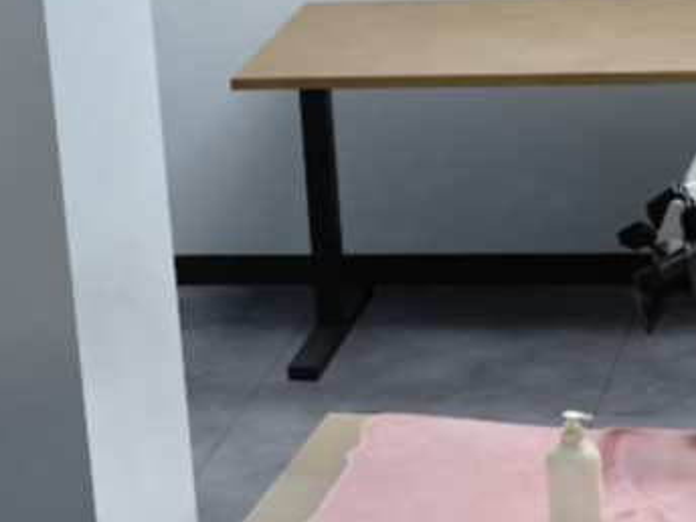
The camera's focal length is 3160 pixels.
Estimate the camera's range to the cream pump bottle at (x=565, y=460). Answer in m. 4.25 m
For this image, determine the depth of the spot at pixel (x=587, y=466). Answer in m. 4.25 m
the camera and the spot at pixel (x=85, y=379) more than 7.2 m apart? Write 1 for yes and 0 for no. 0
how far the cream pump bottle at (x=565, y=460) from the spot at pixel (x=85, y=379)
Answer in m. 0.71 m
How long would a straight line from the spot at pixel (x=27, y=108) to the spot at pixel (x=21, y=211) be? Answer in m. 0.15 m
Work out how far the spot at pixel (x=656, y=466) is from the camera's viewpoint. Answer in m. 4.53 m
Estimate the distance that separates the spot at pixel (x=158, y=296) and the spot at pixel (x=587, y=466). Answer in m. 0.62 m
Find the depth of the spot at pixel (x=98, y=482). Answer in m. 3.98 m
